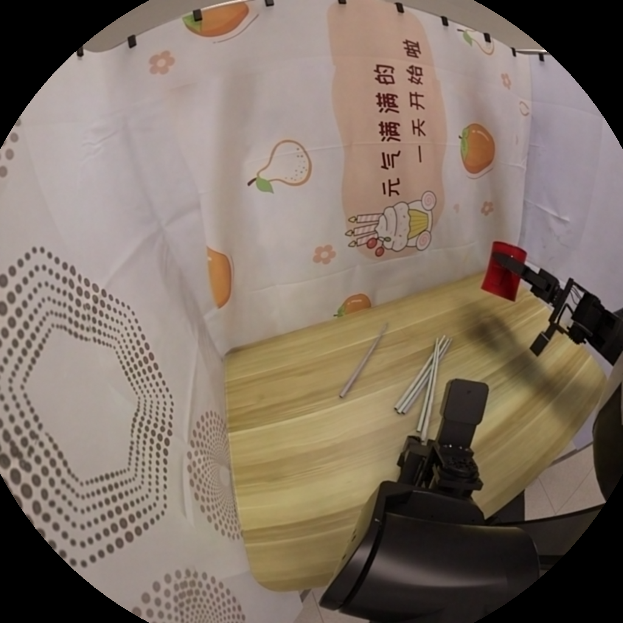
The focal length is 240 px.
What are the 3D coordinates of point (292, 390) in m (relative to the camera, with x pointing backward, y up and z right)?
(-0.521, -0.178, -0.042)

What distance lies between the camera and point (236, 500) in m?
0.348

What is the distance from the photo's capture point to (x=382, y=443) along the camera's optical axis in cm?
39.8

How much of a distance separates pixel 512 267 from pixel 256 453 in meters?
0.626

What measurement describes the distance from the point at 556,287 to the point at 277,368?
0.655m

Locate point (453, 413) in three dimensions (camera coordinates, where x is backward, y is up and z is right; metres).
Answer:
(-0.205, -0.105, 0.147)

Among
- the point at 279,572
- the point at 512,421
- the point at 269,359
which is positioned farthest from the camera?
the point at 269,359

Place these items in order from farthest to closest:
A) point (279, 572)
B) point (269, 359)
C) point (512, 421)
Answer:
point (269, 359) > point (512, 421) > point (279, 572)

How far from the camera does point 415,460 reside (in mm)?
239

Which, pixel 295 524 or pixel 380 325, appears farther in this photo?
pixel 380 325

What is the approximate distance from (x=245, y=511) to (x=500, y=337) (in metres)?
0.717

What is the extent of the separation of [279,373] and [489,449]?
498 millimetres

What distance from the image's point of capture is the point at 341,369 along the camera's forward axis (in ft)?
1.778

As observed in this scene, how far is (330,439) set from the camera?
1.393 ft

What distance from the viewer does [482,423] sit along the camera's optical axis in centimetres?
37.1

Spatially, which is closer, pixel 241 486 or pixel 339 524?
pixel 339 524

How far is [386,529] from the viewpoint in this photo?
0.087 metres

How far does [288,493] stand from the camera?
1.158 feet

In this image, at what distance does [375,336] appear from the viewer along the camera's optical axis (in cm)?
59.7

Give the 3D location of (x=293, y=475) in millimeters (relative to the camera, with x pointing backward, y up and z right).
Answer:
(-379, -306, -33)

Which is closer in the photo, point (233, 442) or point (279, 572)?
point (279, 572)

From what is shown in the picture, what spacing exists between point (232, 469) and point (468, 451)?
42.5 cm

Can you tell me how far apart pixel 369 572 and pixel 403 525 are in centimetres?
3.5
